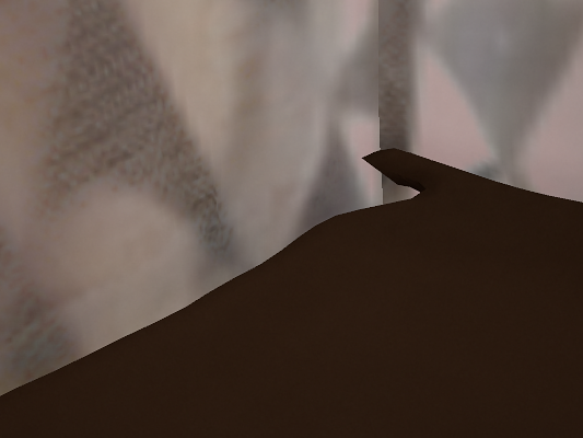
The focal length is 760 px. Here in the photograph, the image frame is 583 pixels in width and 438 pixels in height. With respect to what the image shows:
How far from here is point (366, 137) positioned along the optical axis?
0.24 meters

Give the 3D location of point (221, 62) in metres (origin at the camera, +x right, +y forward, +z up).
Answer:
(-0.018, 0.192, 0.039)

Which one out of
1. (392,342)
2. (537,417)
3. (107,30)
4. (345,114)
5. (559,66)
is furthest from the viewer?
(345,114)

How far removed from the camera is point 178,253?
196 mm

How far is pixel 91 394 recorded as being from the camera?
0.426ft

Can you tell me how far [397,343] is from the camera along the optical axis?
137 millimetres

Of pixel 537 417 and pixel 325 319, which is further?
pixel 325 319

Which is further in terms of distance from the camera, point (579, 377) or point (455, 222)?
point (455, 222)

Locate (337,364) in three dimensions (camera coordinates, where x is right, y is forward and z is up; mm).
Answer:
(8, 132, -25)

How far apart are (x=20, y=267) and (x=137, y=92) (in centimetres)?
4.7

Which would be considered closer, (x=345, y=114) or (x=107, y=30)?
(x=107, y=30)

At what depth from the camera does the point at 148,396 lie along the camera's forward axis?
0.13m

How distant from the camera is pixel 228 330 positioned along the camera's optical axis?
145 millimetres

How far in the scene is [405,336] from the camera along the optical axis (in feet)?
0.46

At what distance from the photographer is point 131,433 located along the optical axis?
12.0 cm

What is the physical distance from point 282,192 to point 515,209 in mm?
69

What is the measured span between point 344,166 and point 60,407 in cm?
13.6

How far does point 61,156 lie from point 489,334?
0.10m

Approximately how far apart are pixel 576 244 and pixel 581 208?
0.063ft

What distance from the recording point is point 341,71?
227 mm

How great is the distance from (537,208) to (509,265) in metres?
0.03

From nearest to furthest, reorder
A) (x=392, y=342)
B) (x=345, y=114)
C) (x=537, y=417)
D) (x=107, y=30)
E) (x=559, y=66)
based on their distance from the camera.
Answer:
(x=537, y=417), (x=392, y=342), (x=107, y=30), (x=559, y=66), (x=345, y=114)

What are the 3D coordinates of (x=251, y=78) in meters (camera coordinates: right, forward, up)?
(-0.011, 0.201, 0.037)
